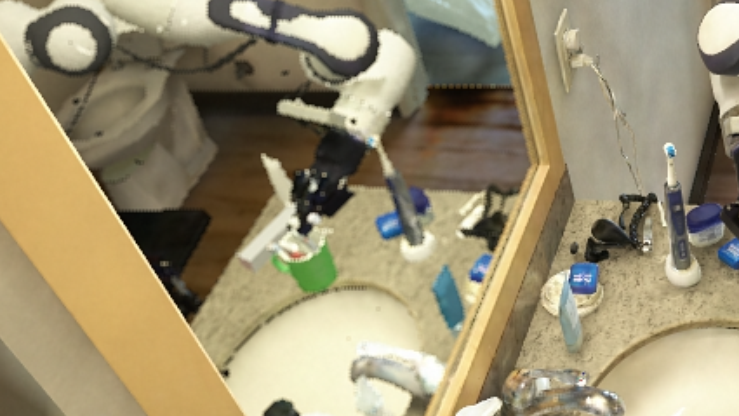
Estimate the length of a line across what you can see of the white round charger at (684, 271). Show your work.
Physical size ≈ 4.7 cm
Opposite edges: (666, 271), (700, 271)
Apparent size = 700 - 666 = 34 px
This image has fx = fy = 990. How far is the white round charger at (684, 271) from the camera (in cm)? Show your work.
Distance = focal length · physical size / apparent size = 990 · 4.7 / 34 = 136.9 cm
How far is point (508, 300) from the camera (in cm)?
136.7
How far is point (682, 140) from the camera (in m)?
2.472
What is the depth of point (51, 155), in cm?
61.1
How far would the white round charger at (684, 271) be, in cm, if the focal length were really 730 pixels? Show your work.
Distance = focal length · physical size / apparent size = 730 · 4.7 / 34 = 100.9 cm
